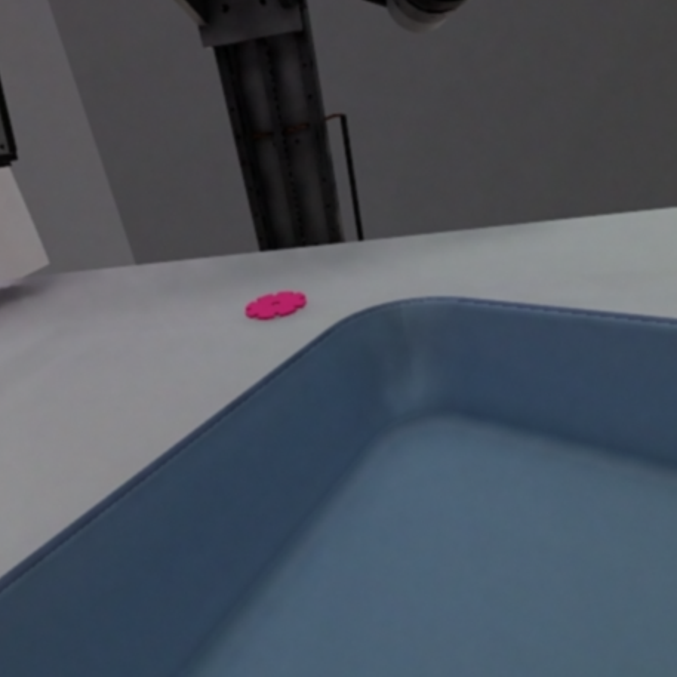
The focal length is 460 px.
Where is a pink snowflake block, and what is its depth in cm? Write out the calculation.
Position in the image: (282, 310)
Endpoints: (244, 311), (306, 299)
Size in pixels = sqrt((306 - 244)**2 + (311 - 299)**2) = 63 px
Actual size ~ 3.3 cm
Distance from the camera = focal length * actual size / size in pixels = 460 * 3.3 / 63 = 24.1 cm
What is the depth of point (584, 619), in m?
0.084
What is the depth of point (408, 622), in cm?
8.8
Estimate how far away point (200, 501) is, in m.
0.091
